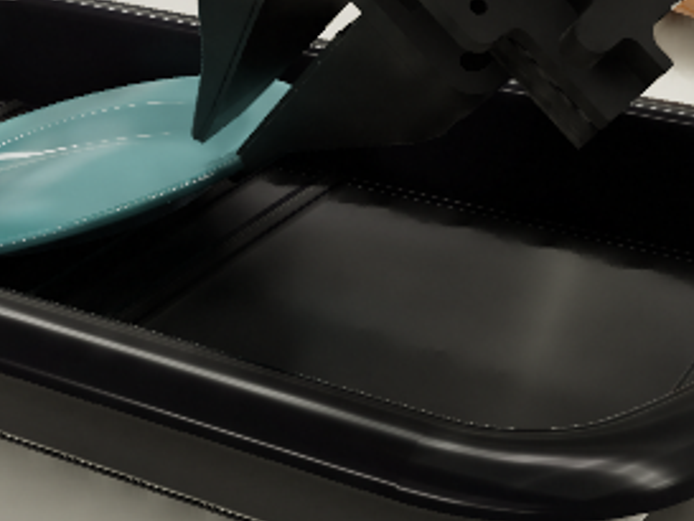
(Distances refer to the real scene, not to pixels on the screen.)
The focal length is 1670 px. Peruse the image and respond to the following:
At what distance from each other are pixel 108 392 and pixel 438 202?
0.460 feet

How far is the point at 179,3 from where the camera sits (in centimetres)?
48.5

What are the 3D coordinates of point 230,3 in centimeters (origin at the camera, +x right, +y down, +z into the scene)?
(-1.9, -4.1, 26.3)

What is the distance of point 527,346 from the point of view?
299 mm

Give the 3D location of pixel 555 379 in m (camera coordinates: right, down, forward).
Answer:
(0.035, 0.020, 0.288)

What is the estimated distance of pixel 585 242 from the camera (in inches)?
13.38

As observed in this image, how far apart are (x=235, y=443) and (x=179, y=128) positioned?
14.5cm

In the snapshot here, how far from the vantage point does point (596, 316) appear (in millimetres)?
310

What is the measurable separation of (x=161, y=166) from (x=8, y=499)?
0.096 meters

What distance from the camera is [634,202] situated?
33.5cm

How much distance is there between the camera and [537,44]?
223 mm

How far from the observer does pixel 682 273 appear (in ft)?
1.075

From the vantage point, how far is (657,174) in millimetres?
331

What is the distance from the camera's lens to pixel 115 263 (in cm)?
32.4

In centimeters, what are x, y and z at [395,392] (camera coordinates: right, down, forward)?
(0.8, 2.2, 28.3)
